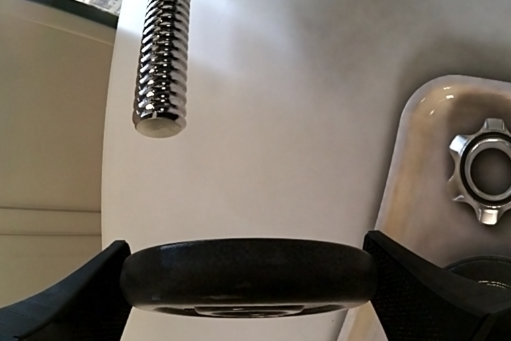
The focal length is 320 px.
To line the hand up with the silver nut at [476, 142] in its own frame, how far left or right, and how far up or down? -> 4.3in right, 1.7in up
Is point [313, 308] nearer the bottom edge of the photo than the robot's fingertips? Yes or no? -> yes
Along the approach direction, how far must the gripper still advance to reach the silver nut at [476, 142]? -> 0.7in
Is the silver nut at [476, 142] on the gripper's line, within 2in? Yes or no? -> no
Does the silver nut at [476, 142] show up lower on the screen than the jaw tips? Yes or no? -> no
